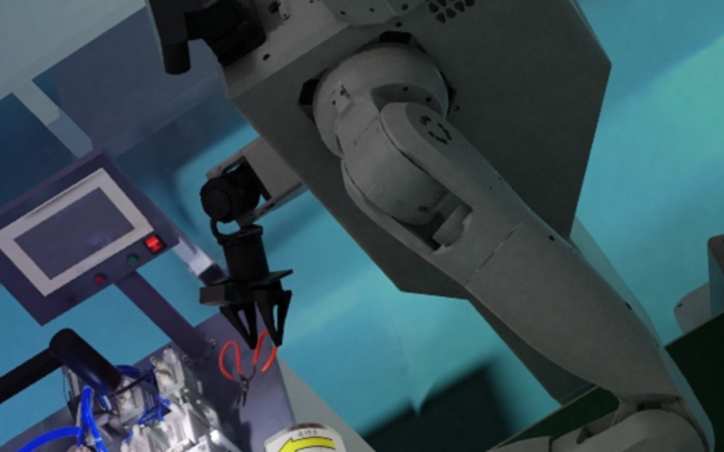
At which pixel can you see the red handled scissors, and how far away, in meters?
(248, 381), 2.857 meters

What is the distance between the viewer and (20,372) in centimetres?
271.0

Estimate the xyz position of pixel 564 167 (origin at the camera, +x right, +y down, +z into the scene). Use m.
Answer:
(0.250, -0.072, 2.507)

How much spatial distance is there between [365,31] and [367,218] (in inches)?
11.18

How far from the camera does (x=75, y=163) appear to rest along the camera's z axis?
2.938m

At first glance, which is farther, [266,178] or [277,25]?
[266,178]

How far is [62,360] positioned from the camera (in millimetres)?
2694

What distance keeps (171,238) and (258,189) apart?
21.9 cm

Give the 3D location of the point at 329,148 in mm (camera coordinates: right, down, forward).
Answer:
(-37, -90, 2353)

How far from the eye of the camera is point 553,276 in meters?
2.207

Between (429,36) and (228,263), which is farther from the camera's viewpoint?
(228,263)

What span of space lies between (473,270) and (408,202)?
0.103 metres

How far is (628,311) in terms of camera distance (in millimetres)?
2230

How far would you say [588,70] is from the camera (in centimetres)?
241.1

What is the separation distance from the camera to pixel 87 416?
279.6 cm

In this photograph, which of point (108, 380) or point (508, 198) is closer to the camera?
point (508, 198)

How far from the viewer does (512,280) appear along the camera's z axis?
7.246 feet

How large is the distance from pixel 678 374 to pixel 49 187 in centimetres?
107.9

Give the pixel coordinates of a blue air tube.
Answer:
(34,444)
